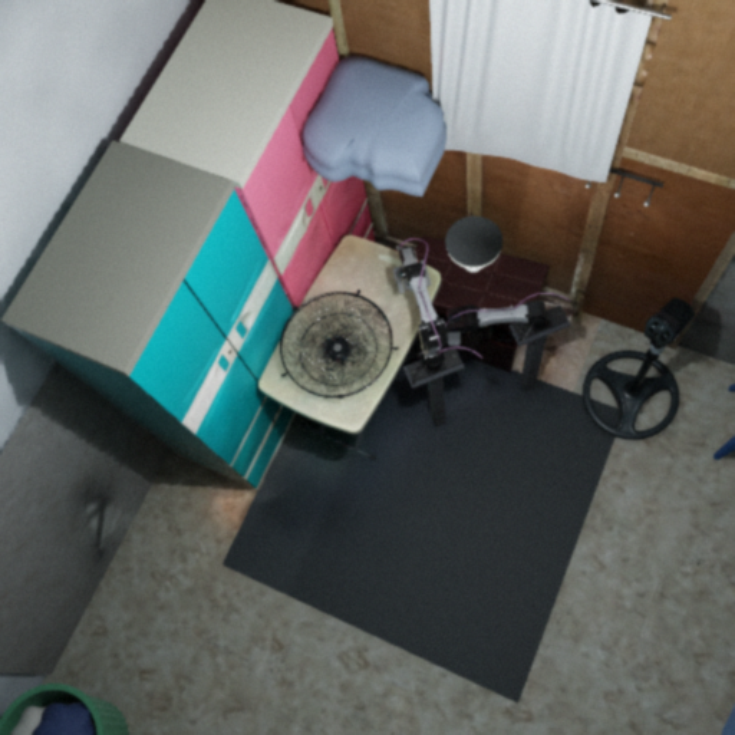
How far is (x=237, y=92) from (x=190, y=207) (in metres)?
0.448

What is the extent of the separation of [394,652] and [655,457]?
1475mm

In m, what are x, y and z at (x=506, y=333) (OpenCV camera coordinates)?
(0.680, -0.166, 4.115)

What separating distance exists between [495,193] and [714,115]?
3.463 ft

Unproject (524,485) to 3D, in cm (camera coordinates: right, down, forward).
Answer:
(72.4, 54.5, 386.1)

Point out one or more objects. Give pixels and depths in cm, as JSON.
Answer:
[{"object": "black wire grille", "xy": [343, 350], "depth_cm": 338.3}, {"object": "teal cabinet door", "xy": [230, 250], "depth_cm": 281.3}, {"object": "pink cabinet door", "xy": [270, 190], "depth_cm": 289.0}, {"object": "folded bedding", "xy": [394, 119], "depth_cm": 283.9}]

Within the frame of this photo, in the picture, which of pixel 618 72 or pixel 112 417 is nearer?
pixel 618 72

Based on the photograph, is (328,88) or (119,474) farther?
(119,474)

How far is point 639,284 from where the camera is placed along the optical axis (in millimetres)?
3652

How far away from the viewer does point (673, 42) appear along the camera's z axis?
7.763 ft

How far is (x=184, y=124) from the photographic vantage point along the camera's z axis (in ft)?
9.012

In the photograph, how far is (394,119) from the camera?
2839 mm

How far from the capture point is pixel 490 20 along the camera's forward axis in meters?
2.540

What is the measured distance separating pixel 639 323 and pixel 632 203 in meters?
0.998

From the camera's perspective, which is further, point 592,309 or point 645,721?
point 592,309

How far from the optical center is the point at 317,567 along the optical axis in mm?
3839

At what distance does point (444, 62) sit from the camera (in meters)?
2.741

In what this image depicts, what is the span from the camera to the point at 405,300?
11.388 ft
